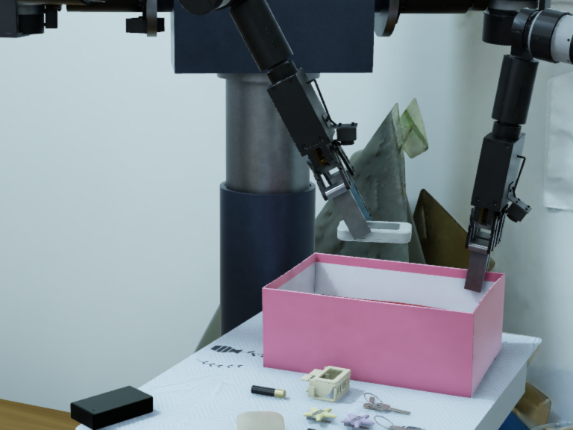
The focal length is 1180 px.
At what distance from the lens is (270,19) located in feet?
4.728

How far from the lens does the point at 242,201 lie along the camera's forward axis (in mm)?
1864

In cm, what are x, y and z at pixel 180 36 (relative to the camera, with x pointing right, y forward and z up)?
(-15.9, 176.9, 26.8)

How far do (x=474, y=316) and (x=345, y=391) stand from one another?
0.185m

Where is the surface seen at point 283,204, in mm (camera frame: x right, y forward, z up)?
(-4, 1859, 16)

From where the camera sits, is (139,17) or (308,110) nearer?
(308,110)

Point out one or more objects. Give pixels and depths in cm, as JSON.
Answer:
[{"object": "purple star clip", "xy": [359, 419], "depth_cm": 136.6}, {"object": "black power bank", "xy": [105, 415], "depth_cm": 135.9}, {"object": "yellow star clip", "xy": [315, 412], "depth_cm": 138.0}, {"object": "pink box", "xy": [441, 344], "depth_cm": 146.6}, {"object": "white wifi router", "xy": [396, 229], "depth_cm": 147.7}]

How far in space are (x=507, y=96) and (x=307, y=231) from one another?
473 millimetres

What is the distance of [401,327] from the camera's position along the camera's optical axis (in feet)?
4.858

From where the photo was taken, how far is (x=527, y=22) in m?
1.514

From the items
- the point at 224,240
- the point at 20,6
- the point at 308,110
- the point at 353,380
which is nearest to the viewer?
the point at 308,110

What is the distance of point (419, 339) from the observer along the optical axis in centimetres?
147.5

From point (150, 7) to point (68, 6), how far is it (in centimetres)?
13.2

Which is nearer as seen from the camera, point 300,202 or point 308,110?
point 308,110

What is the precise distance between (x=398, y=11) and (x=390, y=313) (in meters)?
0.551

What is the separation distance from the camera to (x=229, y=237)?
6.220 feet

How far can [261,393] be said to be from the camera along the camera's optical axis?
1.462 metres

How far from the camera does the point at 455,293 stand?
5.415 feet
